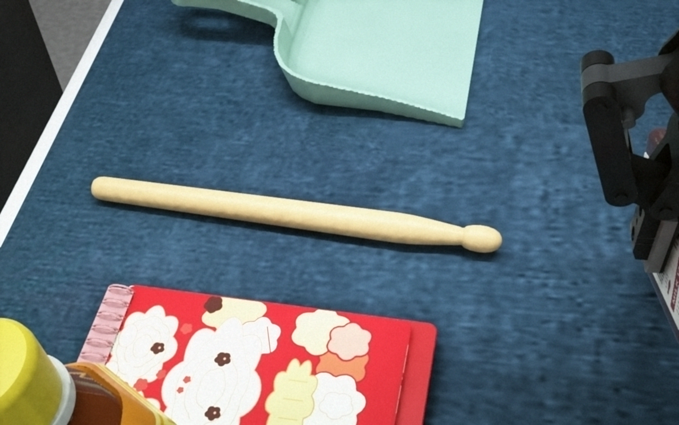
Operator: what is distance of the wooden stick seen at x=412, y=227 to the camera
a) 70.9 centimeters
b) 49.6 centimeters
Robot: b
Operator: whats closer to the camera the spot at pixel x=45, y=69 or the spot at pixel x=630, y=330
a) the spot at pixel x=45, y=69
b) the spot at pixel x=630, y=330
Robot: b
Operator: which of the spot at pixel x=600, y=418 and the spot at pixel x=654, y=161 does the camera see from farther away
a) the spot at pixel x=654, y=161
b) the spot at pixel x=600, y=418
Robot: b
